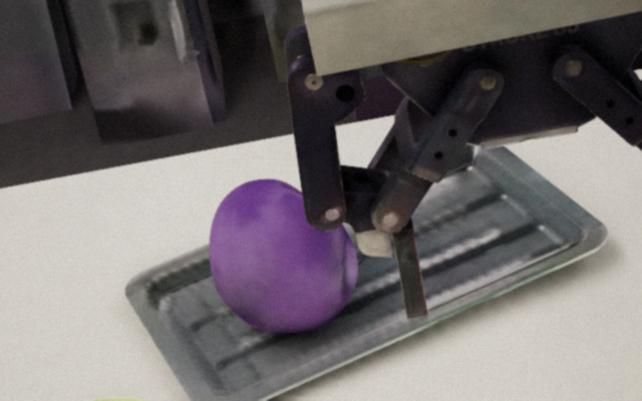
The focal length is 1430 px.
[request] For the purple rounded toy at column 258, row 260 and the point at column 622, row 109, which is farther from the camera?
1. the purple rounded toy at column 258, row 260 2. the point at column 622, row 109
[reply] 1
[request] How much extra distance from the camera does the point at column 501, row 189 have compared with the point at column 611, row 373?
1. 4 centimetres 2. 7 centimetres 3. 13 centimetres
[reply] 3
[request] At what distance from the camera does the point at column 628, row 242 appear?
1. 51 centimetres 2. 75 centimetres
[reply] 2
